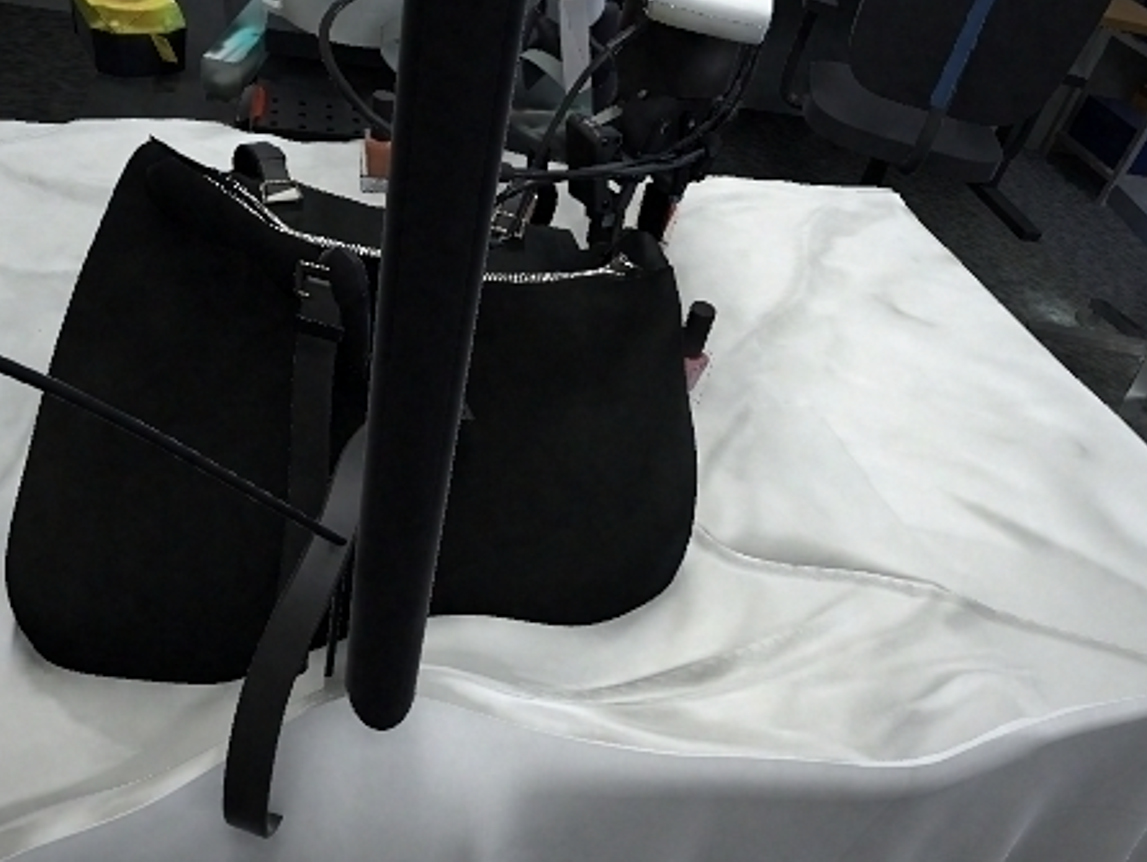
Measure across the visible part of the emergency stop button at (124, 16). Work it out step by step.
Actual span: about 10.9 cm
Edge pixels: (74, 16), (181, 16)
Apparent span = 181 - 74 = 107 px
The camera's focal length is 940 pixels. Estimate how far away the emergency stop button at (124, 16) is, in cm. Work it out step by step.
Depth = focal length * actual span / apparent span = 940 * 10.9 / 107 = 95.8 cm
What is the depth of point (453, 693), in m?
0.39
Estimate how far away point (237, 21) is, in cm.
102.4
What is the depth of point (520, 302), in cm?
40.5
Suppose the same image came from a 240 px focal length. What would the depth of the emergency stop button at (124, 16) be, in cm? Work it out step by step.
Depth = focal length * actual span / apparent span = 240 * 10.9 / 107 = 24.4 cm
